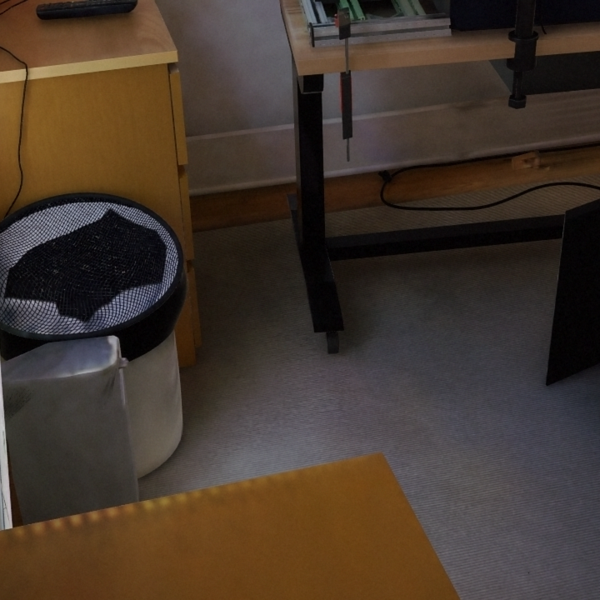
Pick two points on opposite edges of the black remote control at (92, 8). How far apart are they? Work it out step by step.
True span ~ 21.0 cm
Endpoints: (36, 12), (136, 5)
Span in the image = sqrt((136 - 36)**2 + (12 - 5)**2) = 100 px
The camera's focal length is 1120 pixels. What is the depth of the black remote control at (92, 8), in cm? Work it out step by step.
Depth = focal length * true span / span in the image = 1120 * 21.0 / 100 = 235.2 cm
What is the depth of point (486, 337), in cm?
263.7
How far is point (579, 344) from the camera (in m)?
2.457
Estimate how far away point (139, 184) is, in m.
2.313
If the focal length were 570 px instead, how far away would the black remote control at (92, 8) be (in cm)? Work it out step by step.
Depth = focal length * true span / span in the image = 570 * 21.0 / 100 = 119.7 cm
